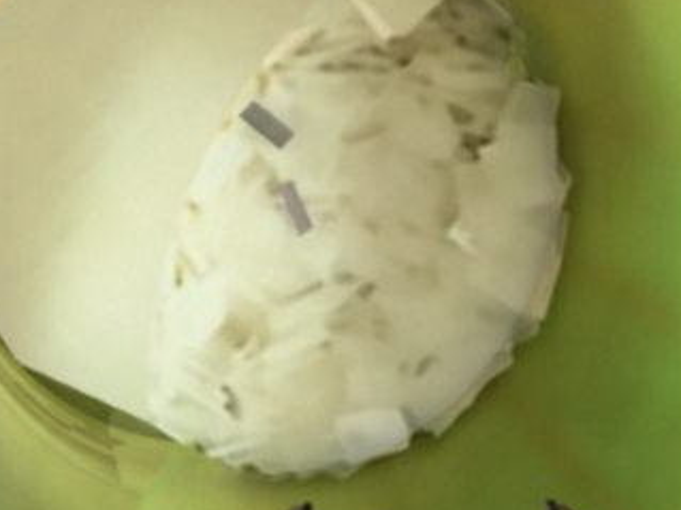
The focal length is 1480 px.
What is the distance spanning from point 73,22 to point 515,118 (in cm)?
17.4

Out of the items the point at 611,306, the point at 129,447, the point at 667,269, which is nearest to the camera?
the point at 667,269

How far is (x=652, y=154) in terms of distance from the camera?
19.81 inches

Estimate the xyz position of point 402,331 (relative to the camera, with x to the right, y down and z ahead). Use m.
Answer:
(0.024, 0.030, 0.581)

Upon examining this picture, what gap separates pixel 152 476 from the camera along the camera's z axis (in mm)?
585

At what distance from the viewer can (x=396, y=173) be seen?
0.573 m

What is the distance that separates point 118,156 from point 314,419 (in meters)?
0.127

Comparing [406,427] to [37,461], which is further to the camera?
[406,427]

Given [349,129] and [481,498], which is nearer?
[481,498]

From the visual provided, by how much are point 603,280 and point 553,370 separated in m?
0.038

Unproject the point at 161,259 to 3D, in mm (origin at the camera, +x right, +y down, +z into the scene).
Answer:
(-68, 2, 570)

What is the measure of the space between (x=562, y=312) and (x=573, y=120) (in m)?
0.074

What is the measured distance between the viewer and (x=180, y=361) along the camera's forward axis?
57.8 centimetres

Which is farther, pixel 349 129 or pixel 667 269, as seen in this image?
pixel 349 129

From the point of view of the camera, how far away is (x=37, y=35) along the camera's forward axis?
0.560 metres

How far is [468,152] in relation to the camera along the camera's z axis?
0.576 m

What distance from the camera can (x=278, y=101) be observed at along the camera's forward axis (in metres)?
0.567

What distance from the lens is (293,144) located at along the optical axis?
1.865 feet

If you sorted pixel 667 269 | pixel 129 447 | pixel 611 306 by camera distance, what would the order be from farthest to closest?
pixel 129 447
pixel 611 306
pixel 667 269

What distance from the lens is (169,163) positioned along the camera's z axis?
1.853 ft

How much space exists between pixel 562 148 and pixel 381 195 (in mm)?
74

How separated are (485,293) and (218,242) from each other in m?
0.107

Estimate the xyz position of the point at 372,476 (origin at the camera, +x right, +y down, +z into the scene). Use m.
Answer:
(0.012, 0.086, 0.577)
